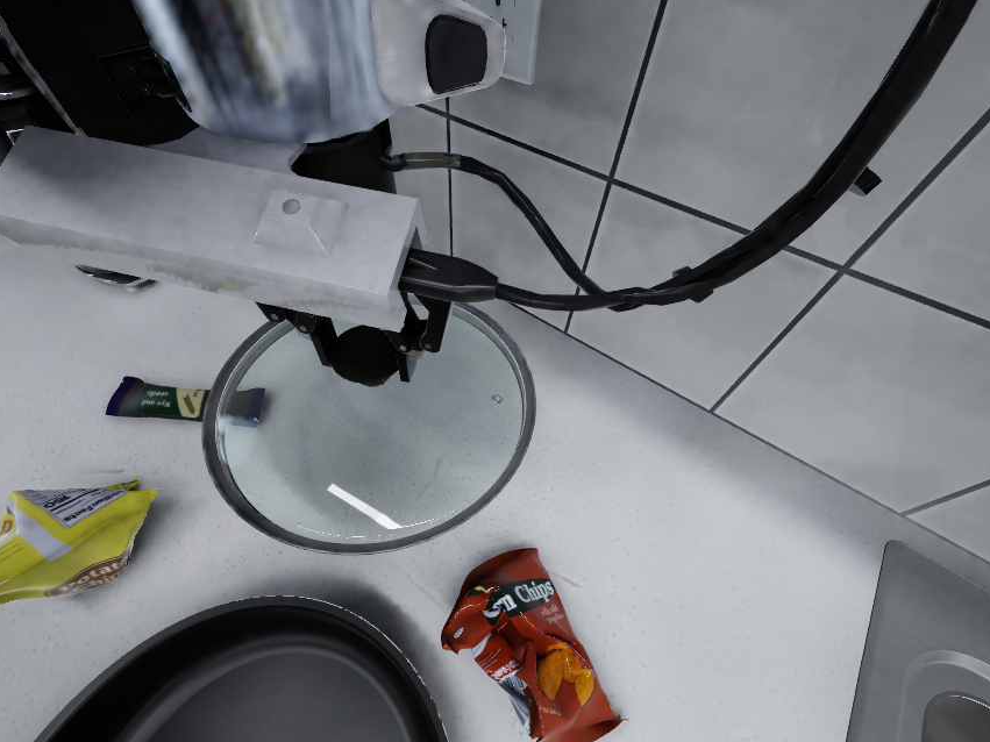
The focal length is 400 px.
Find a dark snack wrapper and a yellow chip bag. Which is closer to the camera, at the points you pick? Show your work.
Dark snack wrapper: at (129, 404), depth ≈ 43.9 cm
Yellow chip bag: at (28, 557), depth ≈ 28.4 cm
Comparison: 28.4 < 43.9
Closer to the camera: yellow chip bag
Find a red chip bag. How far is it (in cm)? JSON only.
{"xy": [533, 672], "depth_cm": 27.1}
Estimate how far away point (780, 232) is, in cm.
11.1
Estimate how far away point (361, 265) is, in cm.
11.4
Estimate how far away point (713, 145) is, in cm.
30.8
